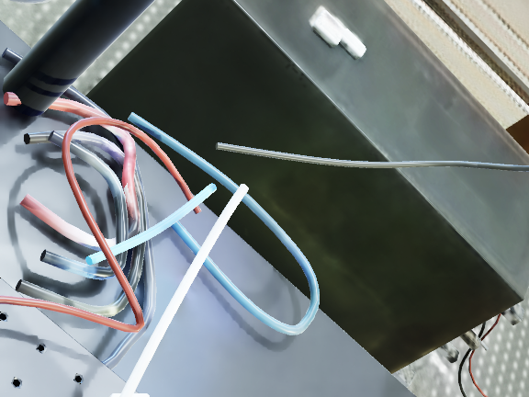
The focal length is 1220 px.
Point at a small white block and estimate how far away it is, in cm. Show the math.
Position in the image: (353, 45)
Edges: (316, 18), (361, 55)
Apparent size = √((361 - 316)² + (55 - 18)²) = 58 px
Actual size ≈ 7.2 cm
Distance = focal length × actual size / apparent size = 1220 × 7.2 / 58 = 151.4 cm
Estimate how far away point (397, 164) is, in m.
0.844
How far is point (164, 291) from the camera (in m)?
0.720
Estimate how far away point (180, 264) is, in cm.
73.8
